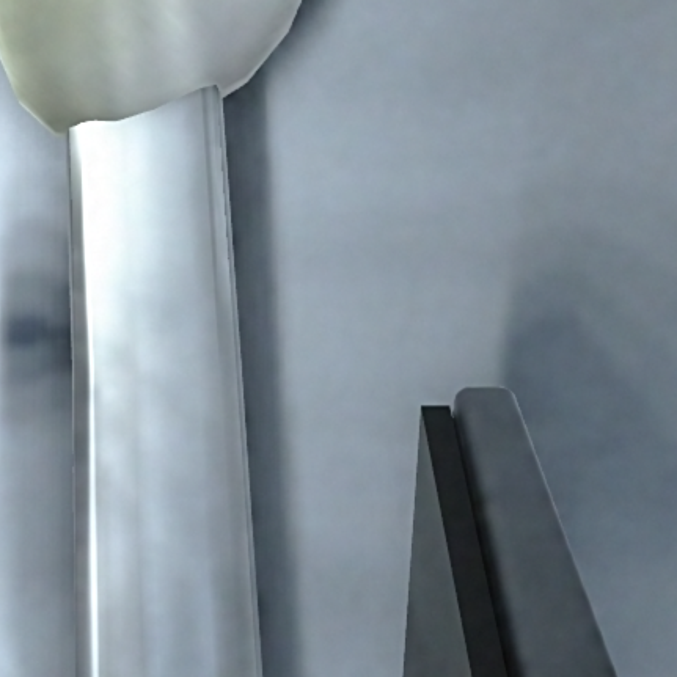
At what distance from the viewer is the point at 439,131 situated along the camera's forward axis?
0.542 feet

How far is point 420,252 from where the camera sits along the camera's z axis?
0.551 feet

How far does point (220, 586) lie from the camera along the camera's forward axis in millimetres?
161

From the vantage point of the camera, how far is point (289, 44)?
0.162 meters

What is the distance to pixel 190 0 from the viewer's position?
0.142 m

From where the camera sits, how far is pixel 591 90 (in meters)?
0.165

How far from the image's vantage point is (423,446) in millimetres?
126

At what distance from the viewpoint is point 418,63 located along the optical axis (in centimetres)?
16.4

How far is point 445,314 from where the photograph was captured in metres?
0.170
